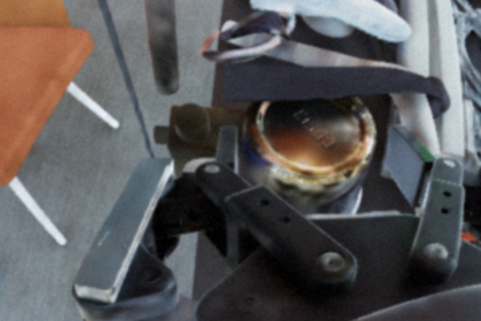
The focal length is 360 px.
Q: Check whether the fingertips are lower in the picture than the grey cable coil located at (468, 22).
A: yes
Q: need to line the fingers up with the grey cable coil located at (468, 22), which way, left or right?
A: right
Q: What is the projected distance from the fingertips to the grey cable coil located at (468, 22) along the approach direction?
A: approximately 5.2 in
